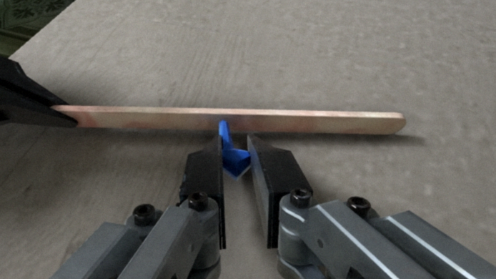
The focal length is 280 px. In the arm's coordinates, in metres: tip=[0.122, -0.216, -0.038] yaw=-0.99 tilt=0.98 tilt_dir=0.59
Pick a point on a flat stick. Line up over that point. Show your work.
Flat stick: pixel (126, 113)
Where the gripper would land: (234, 151)
Gap right in the image ≈ -0.053 m
Gap up in the image ≈ 0.014 m
Image right, in the arm's axes = (cos(yaw), sin(yaw)) = (cos(-0.99), sin(-0.99)) = (0.549, -0.836)
Image up, in the arm's axes = (-sin(yaw), cos(yaw)) = (0.836, 0.549)
Move = gap right × image right + gap up × image up = -0.053 × (0.549, -0.836) + 0.014 × (0.836, 0.549) = (-0.017, 0.052) m
Target = tip + move = (0.122, -0.216) + (-0.017, 0.052) = (0.105, -0.164) m
Distance to move = √((-0.017)² + 0.052²) = 0.055 m
Lined up to begin with (within 0.02 m)? 0.055 ≥ 0.02, so no
